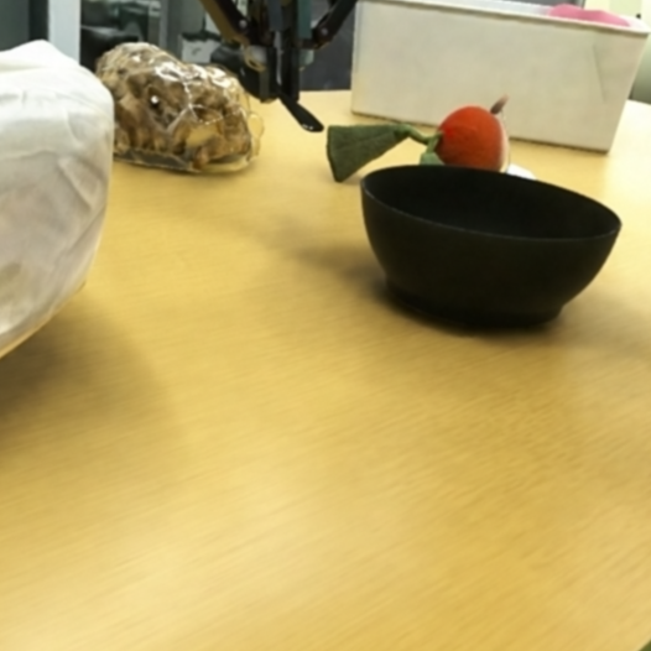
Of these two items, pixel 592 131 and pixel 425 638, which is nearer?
pixel 425 638

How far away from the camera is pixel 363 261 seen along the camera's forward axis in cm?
63.4

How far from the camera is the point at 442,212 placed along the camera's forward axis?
2.137 ft

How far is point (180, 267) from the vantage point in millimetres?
583

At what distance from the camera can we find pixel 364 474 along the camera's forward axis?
384 millimetres

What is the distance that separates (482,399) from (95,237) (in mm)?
210

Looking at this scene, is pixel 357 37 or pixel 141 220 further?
pixel 357 37

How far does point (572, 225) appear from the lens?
61.8 centimetres

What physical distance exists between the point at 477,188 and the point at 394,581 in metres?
0.391

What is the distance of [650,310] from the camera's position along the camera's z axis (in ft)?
1.997

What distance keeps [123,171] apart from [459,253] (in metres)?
0.392

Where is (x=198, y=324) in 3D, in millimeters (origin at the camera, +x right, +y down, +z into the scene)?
(-72, -1, 505)

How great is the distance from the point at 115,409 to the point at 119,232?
25.2cm

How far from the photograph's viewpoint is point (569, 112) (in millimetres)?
1095

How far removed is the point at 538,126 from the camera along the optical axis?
3.646 feet

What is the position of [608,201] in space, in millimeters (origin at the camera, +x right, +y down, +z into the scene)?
(289, -127, 885)

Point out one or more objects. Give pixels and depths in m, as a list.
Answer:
- black bowl [474,243]: 0.499 m
- red plush vegetable [477,140]: 0.803 m

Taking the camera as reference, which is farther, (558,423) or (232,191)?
(232,191)
